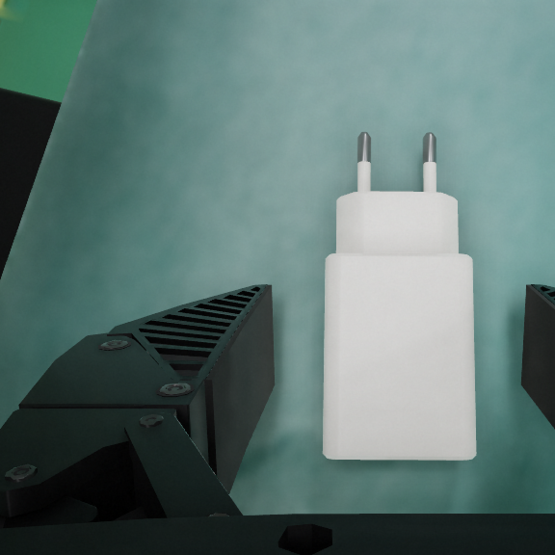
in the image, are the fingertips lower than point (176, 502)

Nope.

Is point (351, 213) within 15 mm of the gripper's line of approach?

Nope.

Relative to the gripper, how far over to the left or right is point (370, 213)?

From here, 7 mm to the left.

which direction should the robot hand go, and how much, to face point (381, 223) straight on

4 mm to the left and 28 mm up in the end effector's frame.

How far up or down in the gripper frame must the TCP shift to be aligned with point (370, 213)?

Jog 30 mm up.

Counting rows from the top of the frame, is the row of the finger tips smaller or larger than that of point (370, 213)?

The row number is larger for the finger tips.

